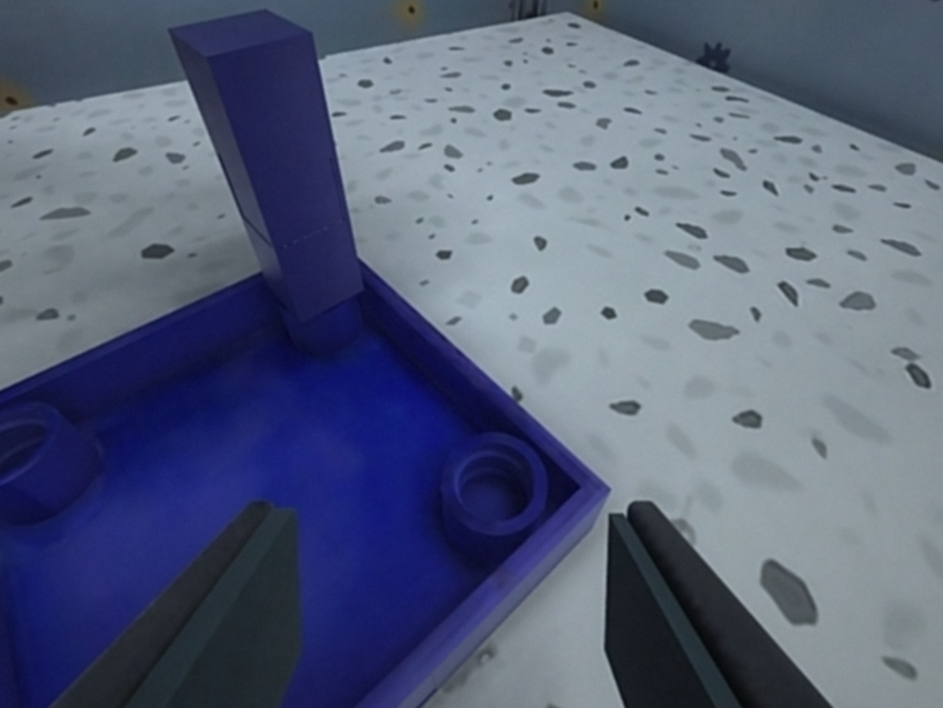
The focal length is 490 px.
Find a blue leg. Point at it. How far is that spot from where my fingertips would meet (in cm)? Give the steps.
Where the fingertips would meet: at (451, 579), depth: about 6.8 cm
Blue leg: at (307, 231), depth: about 17.4 cm
Ahead = object depth - fingertip depth = 17.4 - 6.8 = 10.6 cm
Right of the fingertips: about -5.4 cm
Down from the fingertips: about -6.4 cm
Straight-line distance = sqrt(ahead^2 + right^2 + down^2) = sqrt(10.6^2 + (-5.4)^2 + (-6.4)^2) = 13.5 cm
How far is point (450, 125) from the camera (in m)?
0.39
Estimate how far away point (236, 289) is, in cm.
21.0
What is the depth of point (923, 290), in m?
0.26
